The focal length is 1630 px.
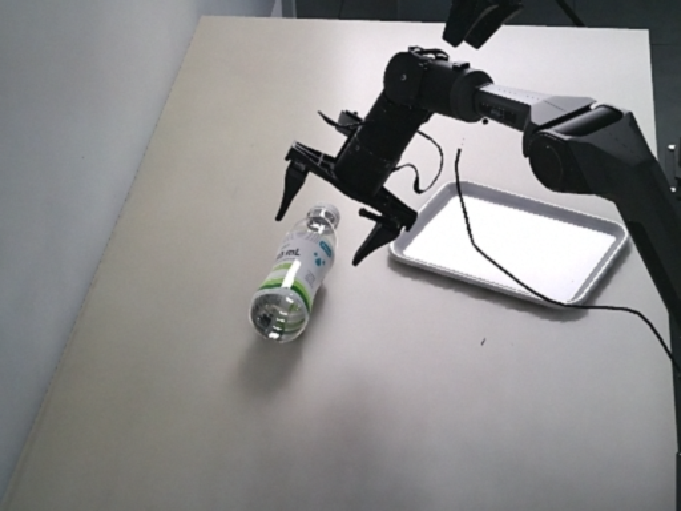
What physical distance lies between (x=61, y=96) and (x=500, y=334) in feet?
1.884

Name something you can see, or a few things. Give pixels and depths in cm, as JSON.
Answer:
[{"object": "clear bottle", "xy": [273, 309], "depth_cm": 187.6}]

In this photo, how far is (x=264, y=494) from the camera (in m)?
1.694

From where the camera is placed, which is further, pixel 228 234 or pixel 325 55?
pixel 325 55

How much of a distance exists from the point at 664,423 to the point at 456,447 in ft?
0.743

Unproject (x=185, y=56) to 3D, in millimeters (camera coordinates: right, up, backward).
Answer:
(-236, 303, -2484)

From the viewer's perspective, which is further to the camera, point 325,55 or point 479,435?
point 325,55

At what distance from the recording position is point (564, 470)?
1.705 meters

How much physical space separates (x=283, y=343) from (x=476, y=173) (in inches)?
16.98

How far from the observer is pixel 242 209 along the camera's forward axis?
213.3 centimetres

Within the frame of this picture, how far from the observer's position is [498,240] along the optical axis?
80.56 inches

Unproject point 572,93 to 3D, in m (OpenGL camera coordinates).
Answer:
(0.333, 0.232, -2.343)

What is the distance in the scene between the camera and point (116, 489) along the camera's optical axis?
171.0 cm

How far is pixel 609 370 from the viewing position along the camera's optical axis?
1835 mm

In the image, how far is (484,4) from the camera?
6.093 feet

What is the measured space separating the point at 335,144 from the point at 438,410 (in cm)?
57.8

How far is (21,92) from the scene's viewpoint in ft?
5.646
